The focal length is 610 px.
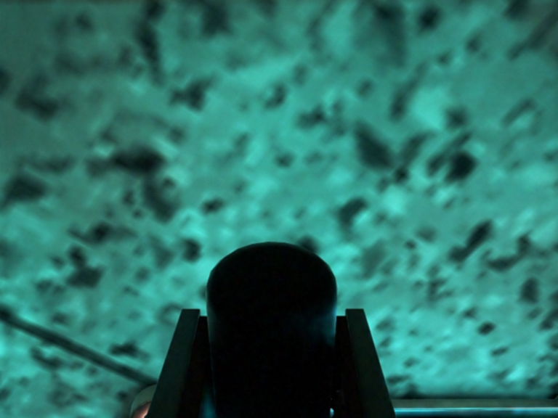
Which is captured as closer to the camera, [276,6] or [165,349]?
[276,6]

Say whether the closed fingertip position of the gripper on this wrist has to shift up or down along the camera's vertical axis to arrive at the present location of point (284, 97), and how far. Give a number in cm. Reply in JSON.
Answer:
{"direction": "up", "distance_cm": 5.8}

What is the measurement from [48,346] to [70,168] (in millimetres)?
68

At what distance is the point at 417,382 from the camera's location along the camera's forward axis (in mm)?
214

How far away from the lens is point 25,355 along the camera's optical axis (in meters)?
0.20

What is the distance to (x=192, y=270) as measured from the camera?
18.6 cm

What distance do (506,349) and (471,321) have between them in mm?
19

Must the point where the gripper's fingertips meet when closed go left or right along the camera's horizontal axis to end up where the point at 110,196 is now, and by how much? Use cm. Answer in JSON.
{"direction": "left", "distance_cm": 4.6}

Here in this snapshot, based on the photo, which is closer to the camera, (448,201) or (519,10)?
(519,10)

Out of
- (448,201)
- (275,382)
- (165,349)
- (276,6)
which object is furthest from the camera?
(165,349)

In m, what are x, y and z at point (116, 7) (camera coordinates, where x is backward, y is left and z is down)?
(-0.145, 0.038, -0.048)

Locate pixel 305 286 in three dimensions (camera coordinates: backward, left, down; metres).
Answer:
(-0.096, -0.004, 0.012)

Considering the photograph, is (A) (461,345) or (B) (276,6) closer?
(B) (276,6)

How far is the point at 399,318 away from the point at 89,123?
0.371ft

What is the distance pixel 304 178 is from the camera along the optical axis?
0.17 metres

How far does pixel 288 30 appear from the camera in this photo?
0.489 feet

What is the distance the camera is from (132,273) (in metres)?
0.18

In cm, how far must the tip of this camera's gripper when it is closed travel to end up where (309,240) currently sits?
6.5

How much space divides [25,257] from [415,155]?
11.7 cm

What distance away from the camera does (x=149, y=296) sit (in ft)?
0.62

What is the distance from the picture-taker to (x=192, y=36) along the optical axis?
14.9cm

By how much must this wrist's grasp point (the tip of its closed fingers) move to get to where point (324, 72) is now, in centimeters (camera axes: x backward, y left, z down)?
(-3.4, -1.3, -6.3)

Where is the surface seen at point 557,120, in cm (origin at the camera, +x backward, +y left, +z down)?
(-16.4, -7.5, -2.4)

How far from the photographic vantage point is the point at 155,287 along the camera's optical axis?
18.8cm

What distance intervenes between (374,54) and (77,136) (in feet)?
0.26

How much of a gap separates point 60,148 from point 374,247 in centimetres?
9.3

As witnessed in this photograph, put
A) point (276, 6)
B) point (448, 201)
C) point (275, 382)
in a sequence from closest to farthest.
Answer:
1. point (275, 382)
2. point (276, 6)
3. point (448, 201)
